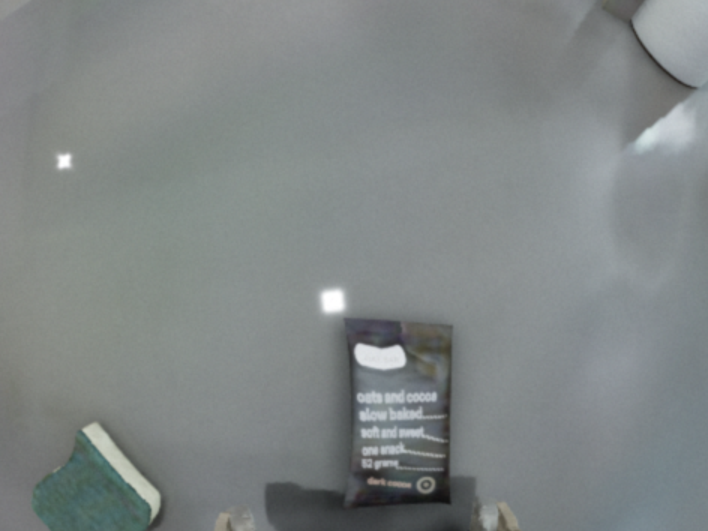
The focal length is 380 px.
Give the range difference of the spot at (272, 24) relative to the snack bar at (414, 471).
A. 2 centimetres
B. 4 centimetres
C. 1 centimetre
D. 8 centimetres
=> D
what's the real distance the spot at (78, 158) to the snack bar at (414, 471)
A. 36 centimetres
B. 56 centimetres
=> A
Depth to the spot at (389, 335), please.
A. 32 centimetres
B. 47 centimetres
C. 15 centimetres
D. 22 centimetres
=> D
